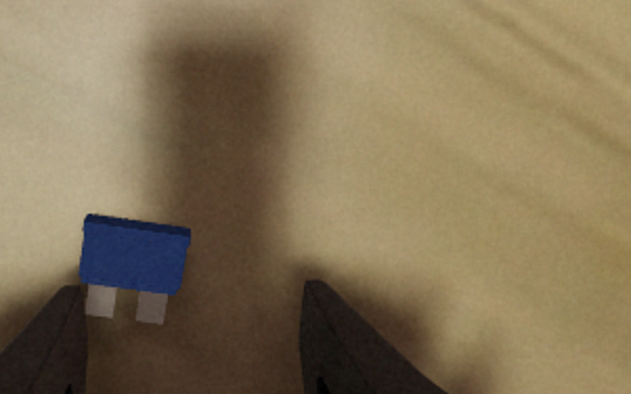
distance from the blue blade fuse at 156,265 to the surface at 323,296 is roughly 3.2cm
The blue blade fuse at 156,265 lies at roughly 11.5cm from the camera.
In the real scene, the surface at 372,336 and the surface at 401,378 are separated by 1.1cm, point to point.
The distance from the camera to the surface at 76,378 is 9.8cm.
